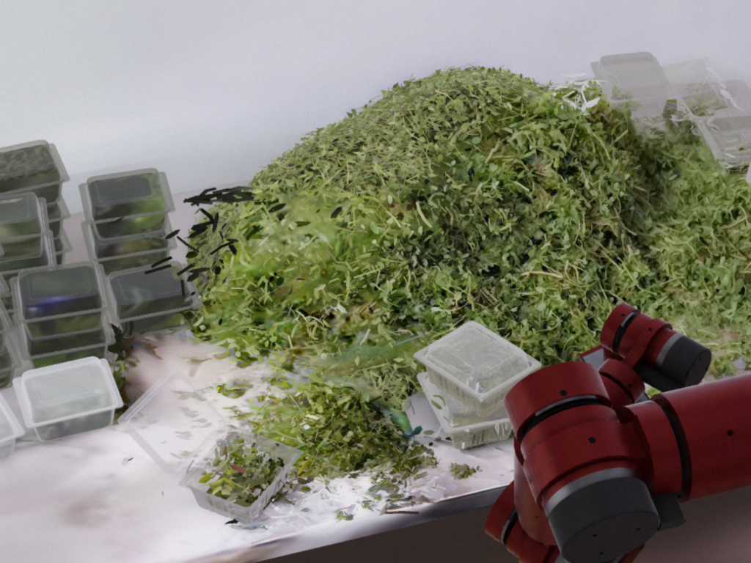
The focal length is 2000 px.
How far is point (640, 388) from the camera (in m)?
2.27
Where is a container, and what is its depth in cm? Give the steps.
Pixel: (42, 391)
Edge pixels: (21, 409), (117, 387)
Span in pixels = √((117 − 21)² + (409 − 387)²) = 98 px
Actual span ≈ 12.9 cm
Distance = focal length × actual span / span in pixels = 2000 × 12.9 / 98 = 263.3 cm
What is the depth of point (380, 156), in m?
2.82
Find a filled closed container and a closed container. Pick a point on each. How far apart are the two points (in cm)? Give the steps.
Filled closed container: pixel (135, 197), depth ≈ 289.9 cm
Closed container: pixel (504, 361), depth ≈ 256.7 cm
Offset in the image plane ≈ 56.1 cm
Depth offset = 289.9 − 256.7 = 33.2 cm
Total distance = √(offset in the image plane² + depth offset²) = √(56.1² + 33.2²) = 65.2 cm
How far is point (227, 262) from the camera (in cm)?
282.4
